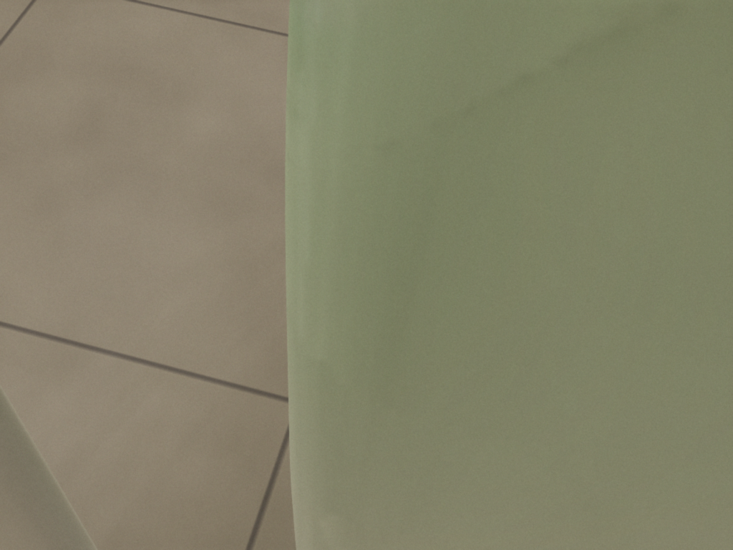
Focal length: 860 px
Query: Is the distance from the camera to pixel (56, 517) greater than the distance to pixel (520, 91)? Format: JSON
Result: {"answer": true}
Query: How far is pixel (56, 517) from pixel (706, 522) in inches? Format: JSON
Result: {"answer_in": 7.1}
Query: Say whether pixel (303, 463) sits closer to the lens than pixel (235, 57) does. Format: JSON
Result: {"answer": true}
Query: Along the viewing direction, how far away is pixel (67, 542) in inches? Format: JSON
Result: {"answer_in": 9.5}
